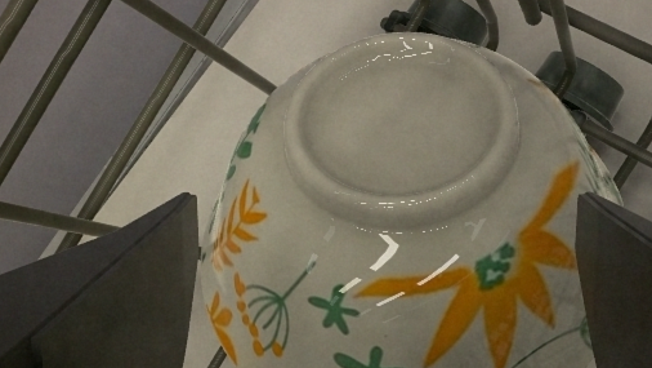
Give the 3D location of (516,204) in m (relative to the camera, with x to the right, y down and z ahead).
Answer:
(0.044, 0.005, 0.192)

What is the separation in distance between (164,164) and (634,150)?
189 millimetres

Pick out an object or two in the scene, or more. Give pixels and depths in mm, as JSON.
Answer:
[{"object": "grey wire dish rack", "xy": [602, 94], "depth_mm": 267}]

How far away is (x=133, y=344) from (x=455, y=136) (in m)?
0.10

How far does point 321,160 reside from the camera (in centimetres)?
19.9

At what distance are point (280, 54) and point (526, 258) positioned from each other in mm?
179

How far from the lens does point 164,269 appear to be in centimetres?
13.5

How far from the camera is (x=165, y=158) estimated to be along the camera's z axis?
1.155 ft

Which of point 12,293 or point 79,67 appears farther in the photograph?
point 79,67

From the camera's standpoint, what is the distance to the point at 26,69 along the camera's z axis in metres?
0.32

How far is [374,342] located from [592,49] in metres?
0.16

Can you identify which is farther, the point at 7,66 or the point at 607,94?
the point at 7,66

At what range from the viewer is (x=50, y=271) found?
0.364 feet

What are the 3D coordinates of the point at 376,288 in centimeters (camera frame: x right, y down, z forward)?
(1.1, 2.3, 18.9)

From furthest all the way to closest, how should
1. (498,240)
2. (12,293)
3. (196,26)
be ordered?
(196,26) → (498,240) → (12,293)

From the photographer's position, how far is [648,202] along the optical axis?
0.28 meters

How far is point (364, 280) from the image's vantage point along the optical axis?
0.19 meters

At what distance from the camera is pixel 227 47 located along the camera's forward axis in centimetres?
35.1
